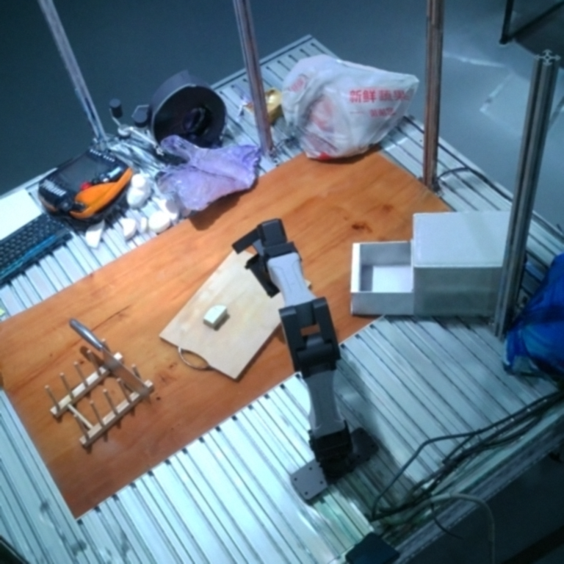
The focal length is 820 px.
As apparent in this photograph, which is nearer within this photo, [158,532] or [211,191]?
[158,532]

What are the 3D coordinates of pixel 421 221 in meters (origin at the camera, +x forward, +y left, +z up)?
(1.943, -0.330, 0.143)

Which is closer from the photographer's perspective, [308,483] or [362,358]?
[308,483]

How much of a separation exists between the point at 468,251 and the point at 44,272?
1144mm

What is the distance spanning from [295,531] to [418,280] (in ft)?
2.05

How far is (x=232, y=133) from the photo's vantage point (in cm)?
249.2

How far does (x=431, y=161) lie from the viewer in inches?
85.52

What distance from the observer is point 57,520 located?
1.80 meters

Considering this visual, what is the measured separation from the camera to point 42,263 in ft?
7.42

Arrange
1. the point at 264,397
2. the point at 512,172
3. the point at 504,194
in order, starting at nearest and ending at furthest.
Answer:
1. the point at 264,397
2. the point at 504,194
3. the point at 512,172

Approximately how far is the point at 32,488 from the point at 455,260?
1.08 meters

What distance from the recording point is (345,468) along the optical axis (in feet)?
5.80

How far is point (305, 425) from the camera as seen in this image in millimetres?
1874

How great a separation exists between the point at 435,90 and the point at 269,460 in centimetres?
96.5

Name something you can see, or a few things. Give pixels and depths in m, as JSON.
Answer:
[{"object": "wooden dish rack", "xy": [99, 376], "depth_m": 1.990}, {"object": "white plastic bag", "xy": [332, 100], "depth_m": 2.296}, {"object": "purple plastic bag", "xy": [203, 178], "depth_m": 2.228}, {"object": "small white chunk", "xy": [168, 205], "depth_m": 2.304}]

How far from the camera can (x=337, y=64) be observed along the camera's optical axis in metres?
2.35

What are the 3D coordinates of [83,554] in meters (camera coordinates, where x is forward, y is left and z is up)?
(1.750, 0.422, -0.580)

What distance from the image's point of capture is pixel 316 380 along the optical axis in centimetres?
155.6
